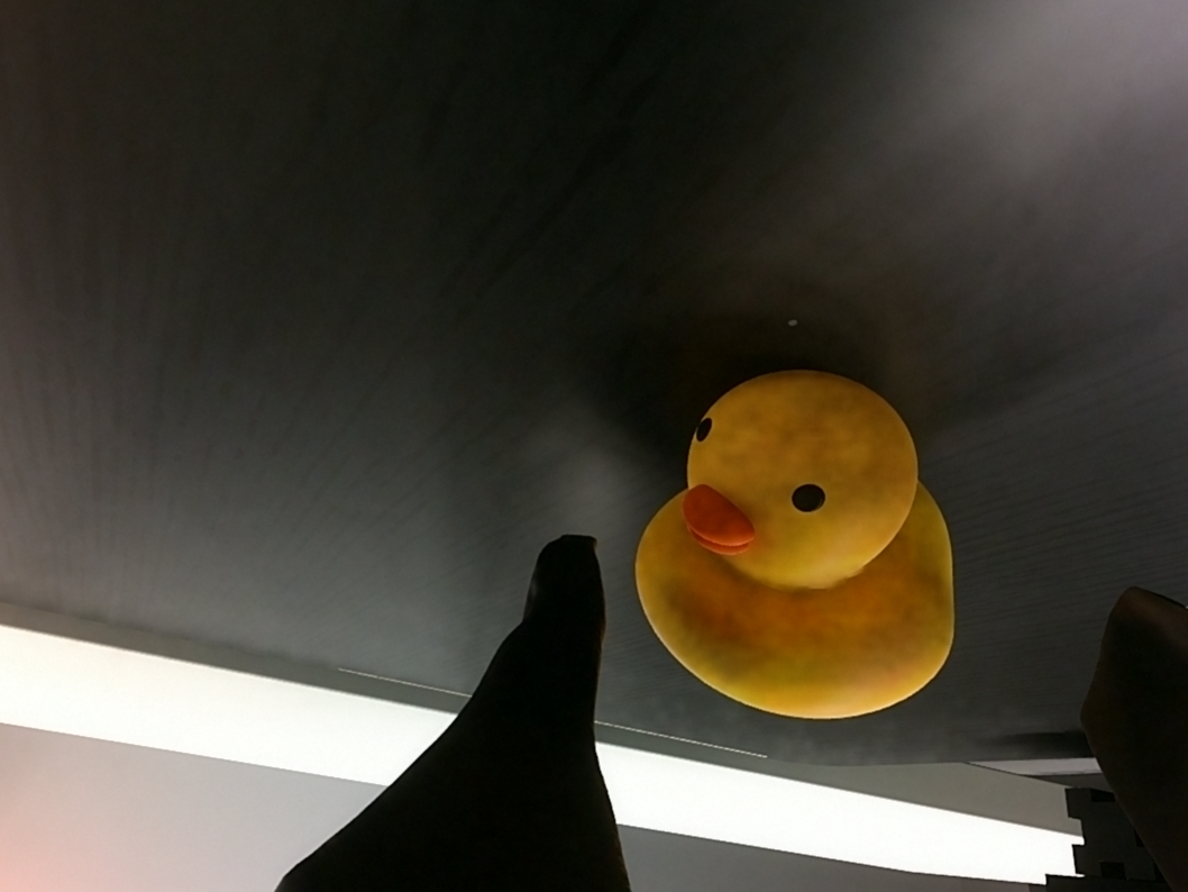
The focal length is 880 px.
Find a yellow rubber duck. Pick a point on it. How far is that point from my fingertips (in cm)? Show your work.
Where the fingertips would meet: pixel (851, 631), depth ≈ 11.6 cm
Yellow rubber duck: pixel (806, 604), depth ≈ 11.3 cm
Forward = object depth − fingertip depth = 11.3 − 11.6 = -0.3 cm
Right of the fingertips ≈ -0.7 cm
Down from the fingertips ≈ -0.4 cm
Straight-line distance = √(forward² + right² + down²) = √((-0.3)² + (-0.7)² + (-0.4)²) = 0.9 cm
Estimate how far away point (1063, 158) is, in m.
0.080
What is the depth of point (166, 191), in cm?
10.1
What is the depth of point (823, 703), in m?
0.112
